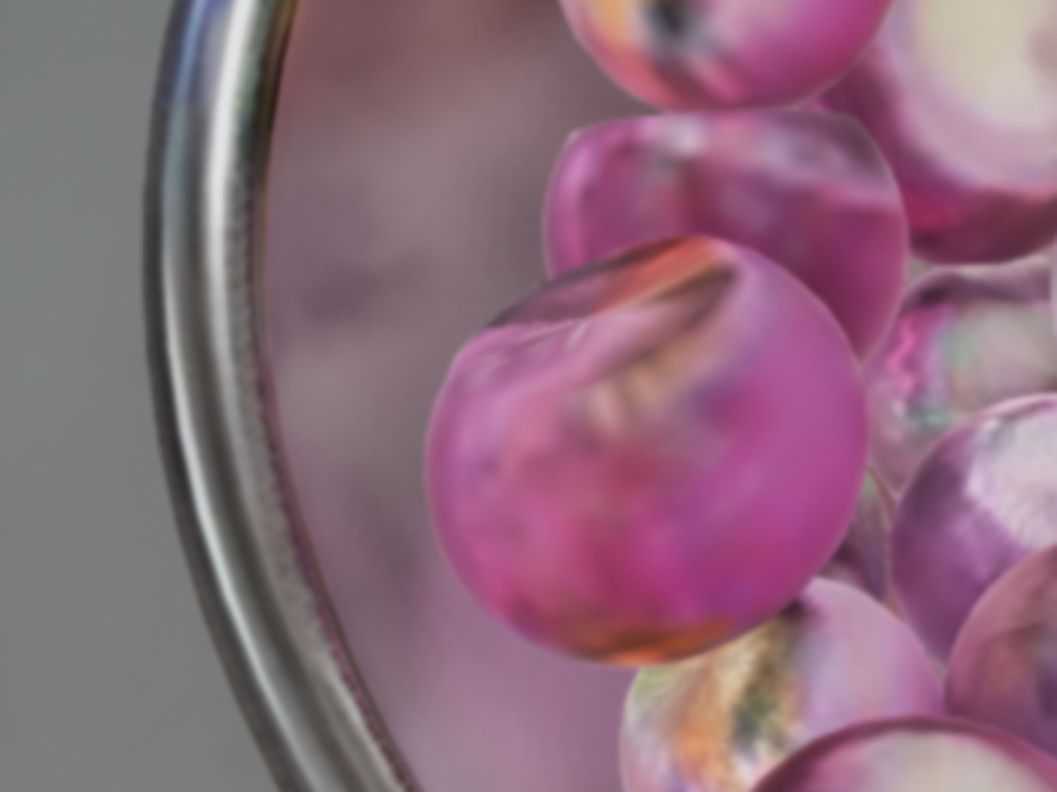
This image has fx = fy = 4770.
Q1. Edge to edge, how wide is the peeled onion @ (567, 442)?
A. 3 in
B. 2 in
A1. B. 2 in

